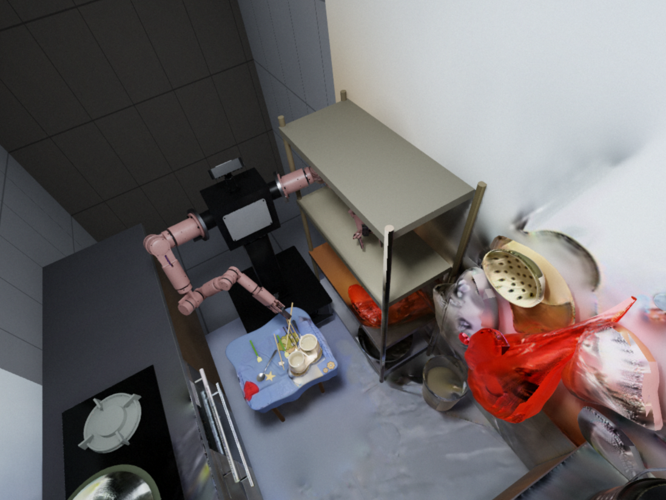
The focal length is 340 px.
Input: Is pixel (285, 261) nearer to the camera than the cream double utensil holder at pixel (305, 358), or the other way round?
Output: The cream double utensil holder at pixel (305, 358)
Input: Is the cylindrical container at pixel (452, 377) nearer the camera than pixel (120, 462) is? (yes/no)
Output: No
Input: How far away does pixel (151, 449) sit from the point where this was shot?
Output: 4.1 ft
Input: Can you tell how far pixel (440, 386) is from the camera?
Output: 6.3 ft
